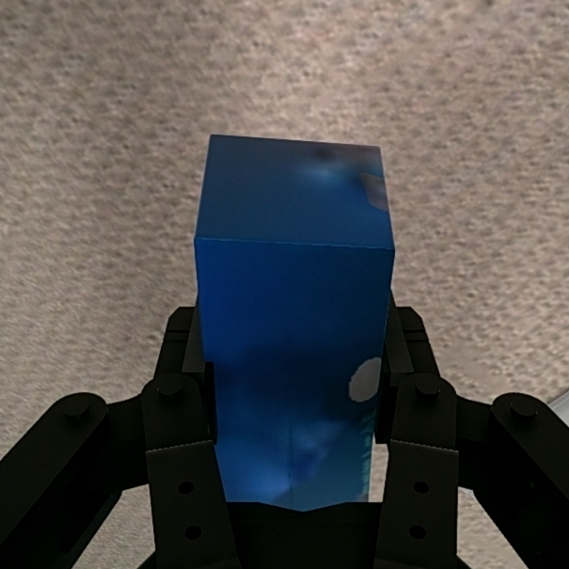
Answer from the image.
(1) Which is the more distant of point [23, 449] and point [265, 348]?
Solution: Point [265, 348].
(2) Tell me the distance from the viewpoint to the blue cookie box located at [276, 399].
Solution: 15.3 cm.
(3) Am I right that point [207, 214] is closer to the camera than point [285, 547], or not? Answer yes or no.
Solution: No.
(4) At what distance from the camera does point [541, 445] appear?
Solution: 12.6 cm.
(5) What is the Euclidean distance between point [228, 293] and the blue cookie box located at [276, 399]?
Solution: 3.0 cm.
